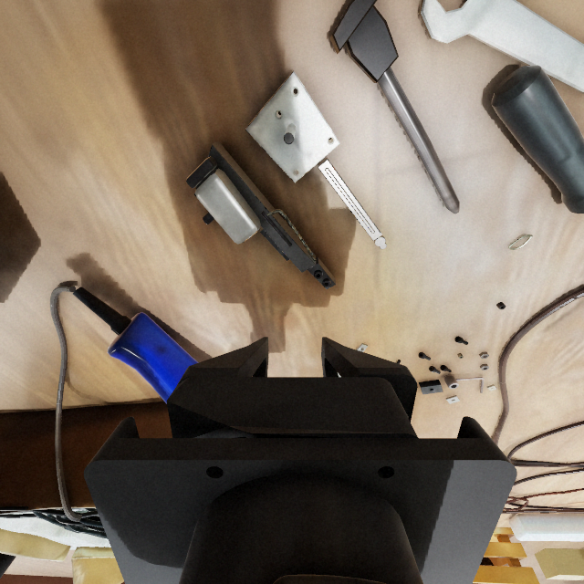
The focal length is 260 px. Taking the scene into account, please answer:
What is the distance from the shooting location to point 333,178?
5.47 inches

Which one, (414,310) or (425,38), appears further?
(414,310)

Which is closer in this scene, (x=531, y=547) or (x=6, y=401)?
(x=6, y=401)

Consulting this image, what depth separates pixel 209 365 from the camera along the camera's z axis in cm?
9.3

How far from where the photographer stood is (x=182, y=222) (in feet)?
0.54

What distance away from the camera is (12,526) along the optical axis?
0.36 metres

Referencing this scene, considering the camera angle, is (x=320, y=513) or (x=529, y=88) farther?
(x=529, y=88)

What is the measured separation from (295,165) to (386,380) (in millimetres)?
107

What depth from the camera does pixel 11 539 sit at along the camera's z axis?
1.246ft

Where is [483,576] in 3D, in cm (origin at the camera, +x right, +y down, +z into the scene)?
(38.5, 57.3, 52.6)

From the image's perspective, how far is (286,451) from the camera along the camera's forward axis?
6.2cm

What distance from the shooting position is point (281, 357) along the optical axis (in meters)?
0.24

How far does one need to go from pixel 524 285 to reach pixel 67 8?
11.27 inches

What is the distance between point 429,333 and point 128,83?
0.25m

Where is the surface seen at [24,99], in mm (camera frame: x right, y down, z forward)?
(-131, -94, 127)

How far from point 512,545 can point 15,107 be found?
0.97 m

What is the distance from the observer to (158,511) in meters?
0.07
